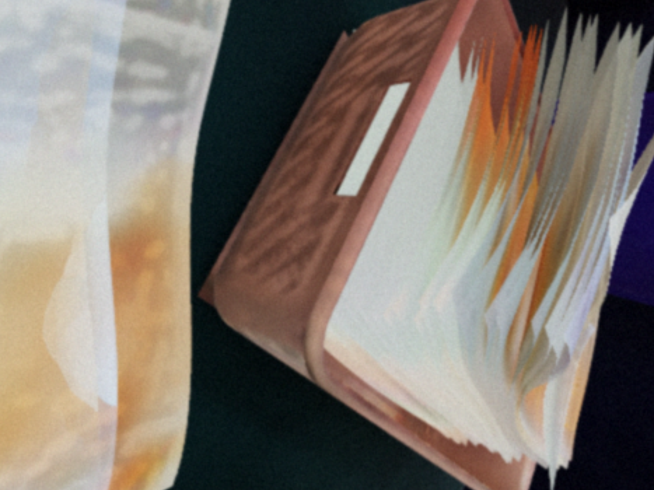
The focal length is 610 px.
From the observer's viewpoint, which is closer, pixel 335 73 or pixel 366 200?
pixel 366 200

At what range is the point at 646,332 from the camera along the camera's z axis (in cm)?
70.9

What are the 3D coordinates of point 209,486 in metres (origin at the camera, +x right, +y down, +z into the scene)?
(-0.059, 0.122, 0.318)

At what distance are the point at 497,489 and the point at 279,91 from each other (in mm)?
321

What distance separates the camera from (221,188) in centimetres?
29.5

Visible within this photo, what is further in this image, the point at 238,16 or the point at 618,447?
the point at 618,447

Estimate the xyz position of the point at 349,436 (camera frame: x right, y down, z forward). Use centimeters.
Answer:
(1.5, 12.8, 41.3)

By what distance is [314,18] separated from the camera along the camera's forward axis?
32.7 cm

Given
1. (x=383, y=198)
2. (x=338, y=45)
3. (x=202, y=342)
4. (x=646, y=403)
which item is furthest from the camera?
(x=646, y=403)

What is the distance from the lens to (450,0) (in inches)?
11.18

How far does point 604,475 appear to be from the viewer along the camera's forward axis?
83.4 centimetres

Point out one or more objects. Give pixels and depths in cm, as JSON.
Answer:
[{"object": "translucent sheets", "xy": [77, 363], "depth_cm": 19.2}]

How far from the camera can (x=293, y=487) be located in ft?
1.223

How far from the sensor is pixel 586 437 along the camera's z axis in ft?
2.717

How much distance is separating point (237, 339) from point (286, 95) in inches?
5.06

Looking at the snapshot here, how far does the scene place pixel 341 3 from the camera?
1.121 feet

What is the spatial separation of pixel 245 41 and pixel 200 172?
0.067 metres

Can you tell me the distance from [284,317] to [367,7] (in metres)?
0.213
